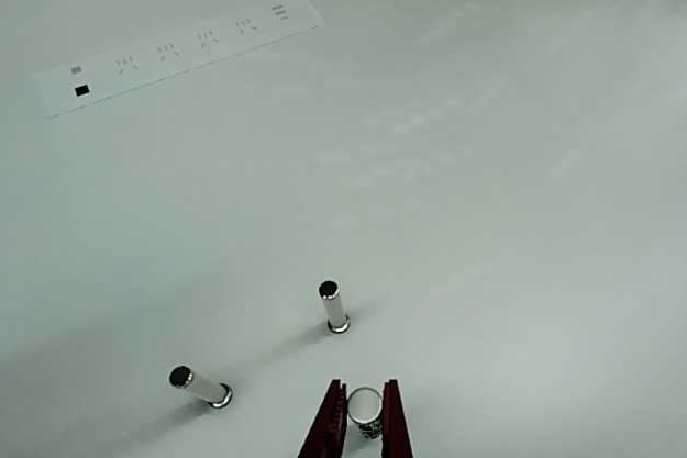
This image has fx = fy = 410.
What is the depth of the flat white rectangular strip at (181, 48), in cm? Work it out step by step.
Actual size: about 29.5 cm
Edges: (33, 98), (311, 5)
Apparent size = sqrt((311 - 33)^2 + (98 - 5)^2) = 293 px
Depth = focal length * actual size / apparent size = 410 * 29.5 / 293 = 41.3 cm
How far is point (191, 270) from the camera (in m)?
0.313
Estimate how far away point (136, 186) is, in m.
0.349
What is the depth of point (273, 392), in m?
0.273
